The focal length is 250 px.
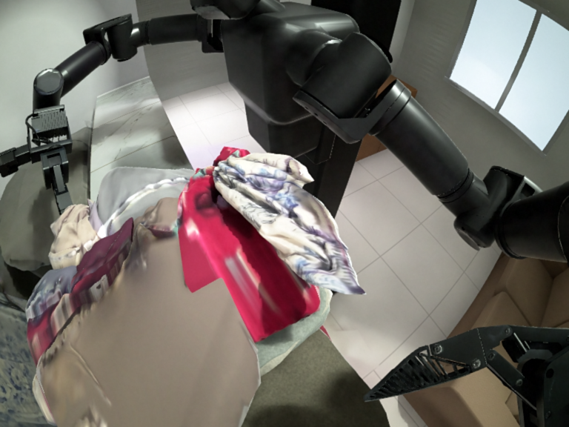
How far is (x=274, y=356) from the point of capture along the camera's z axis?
24.0cm

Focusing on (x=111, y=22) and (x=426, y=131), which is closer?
(x=426, y=131)

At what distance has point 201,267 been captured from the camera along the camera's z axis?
21.9 centimetres

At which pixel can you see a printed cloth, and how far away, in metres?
[288,210], 0.231 metres

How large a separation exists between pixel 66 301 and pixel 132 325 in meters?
0.089

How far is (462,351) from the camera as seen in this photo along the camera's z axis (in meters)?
0.093

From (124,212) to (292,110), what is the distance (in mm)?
334

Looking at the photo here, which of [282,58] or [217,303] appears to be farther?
[282,58]

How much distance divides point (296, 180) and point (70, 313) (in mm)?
280

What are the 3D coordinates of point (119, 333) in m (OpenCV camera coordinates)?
(-0.149, 0.108, 0.170)

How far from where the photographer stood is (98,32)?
368mm

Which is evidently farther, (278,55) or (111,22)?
(111,22)

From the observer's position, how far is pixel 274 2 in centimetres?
33.5

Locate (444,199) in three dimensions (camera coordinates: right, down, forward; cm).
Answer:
(25.0, -2.1, 33.1)

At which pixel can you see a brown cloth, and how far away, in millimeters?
(127, 343), 166 millimeters

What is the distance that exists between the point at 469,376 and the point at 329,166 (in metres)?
1.164

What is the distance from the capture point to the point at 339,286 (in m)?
0.182

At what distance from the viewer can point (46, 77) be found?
0.288 meters

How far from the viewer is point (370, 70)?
0.887ft
